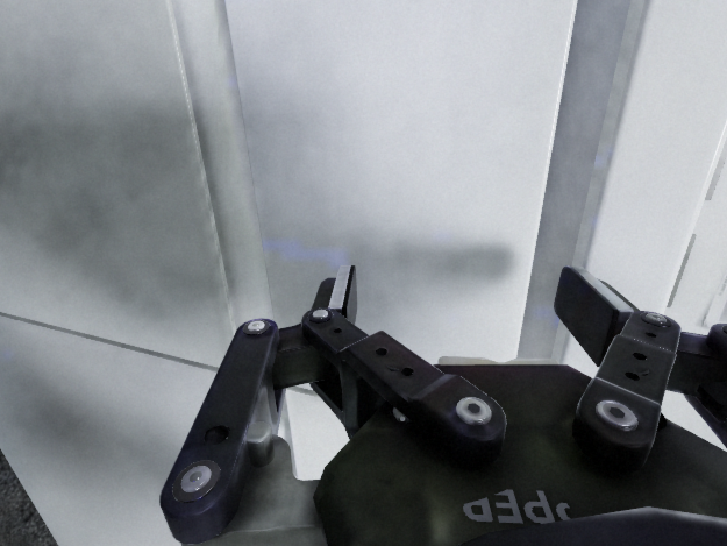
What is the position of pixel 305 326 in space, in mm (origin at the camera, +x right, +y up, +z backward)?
(-17, -16, -109)

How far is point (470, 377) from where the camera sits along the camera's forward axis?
0.089m

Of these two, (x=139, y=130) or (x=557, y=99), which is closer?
(x=557, y=99)

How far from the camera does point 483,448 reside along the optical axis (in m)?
0.064

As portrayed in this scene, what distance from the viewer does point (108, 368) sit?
0.368m

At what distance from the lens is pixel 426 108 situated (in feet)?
0.544

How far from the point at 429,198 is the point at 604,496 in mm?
142

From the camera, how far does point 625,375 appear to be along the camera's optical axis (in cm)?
7.9

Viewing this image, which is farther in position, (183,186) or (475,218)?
(183,186)

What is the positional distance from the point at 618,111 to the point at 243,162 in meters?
0.201

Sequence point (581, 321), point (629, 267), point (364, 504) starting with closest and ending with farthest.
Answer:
point (364, 504), point (581, 321), point (629, 267)

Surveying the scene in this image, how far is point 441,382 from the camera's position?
7.6 cm

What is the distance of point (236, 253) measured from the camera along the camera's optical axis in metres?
0.270

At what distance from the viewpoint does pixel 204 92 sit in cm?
22.6

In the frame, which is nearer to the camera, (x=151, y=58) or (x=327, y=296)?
(x=327, y=296)

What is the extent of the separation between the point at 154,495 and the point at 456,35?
0.559 metres

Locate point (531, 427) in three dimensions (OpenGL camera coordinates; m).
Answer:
(0.034, -0.031, -0.075)

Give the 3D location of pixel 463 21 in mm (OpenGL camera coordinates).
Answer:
(41, 102, -147)

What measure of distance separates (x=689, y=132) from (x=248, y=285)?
26.1cm

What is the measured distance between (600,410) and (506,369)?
0.026 meters

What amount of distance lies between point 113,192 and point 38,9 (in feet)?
0.358

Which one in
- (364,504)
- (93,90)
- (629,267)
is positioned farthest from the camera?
(93,90)

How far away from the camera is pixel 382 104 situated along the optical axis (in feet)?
0.563
